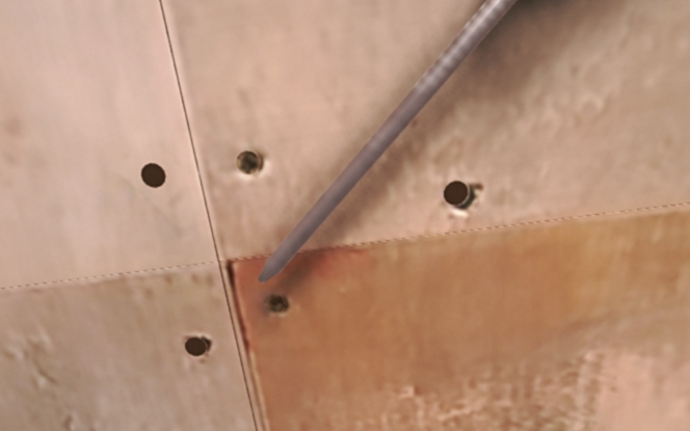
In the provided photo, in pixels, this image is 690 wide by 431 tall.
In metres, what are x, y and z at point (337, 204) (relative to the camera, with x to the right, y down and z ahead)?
(-0.003, -0.003, 0.120)

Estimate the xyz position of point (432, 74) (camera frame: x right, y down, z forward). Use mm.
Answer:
(22, -37, 112)

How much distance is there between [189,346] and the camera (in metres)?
0.144

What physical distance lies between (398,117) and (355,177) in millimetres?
20

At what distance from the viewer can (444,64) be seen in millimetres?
111

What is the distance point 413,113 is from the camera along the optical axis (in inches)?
4.48

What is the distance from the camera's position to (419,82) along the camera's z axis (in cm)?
11.3

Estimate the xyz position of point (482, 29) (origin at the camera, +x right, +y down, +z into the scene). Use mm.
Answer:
(34, -47, 109)

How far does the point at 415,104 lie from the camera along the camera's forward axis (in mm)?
113

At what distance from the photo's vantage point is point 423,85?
0.112 meters

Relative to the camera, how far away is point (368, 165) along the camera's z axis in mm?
117

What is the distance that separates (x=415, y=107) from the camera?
11.3 cm

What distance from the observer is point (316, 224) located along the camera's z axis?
0.121 metres
